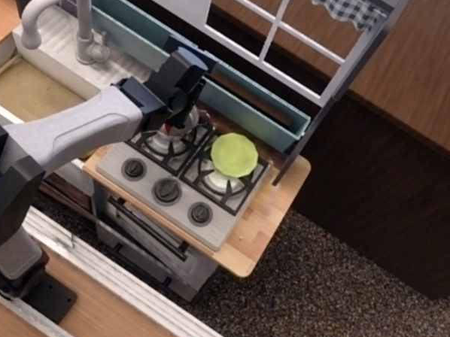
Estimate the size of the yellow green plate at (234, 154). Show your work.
True span ≈ 9.5 cm
Edge pixels: (216, 140), (252, 170)
Apparent span = √((252 - 216)² + (170 - 140)²) = 47 px
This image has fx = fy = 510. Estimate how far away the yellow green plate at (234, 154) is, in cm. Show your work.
Distance from the camera = focal length × true span / apparent span = 510 × 9.5 / 47 = 103.1 cm
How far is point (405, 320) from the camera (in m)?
1.524
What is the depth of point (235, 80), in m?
1.000
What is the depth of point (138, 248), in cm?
128.5
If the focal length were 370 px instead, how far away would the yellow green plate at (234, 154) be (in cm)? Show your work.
Distance from the camera = focal length × true span / apparent span = 370 × 9.5 / 47 = 74.8 cm
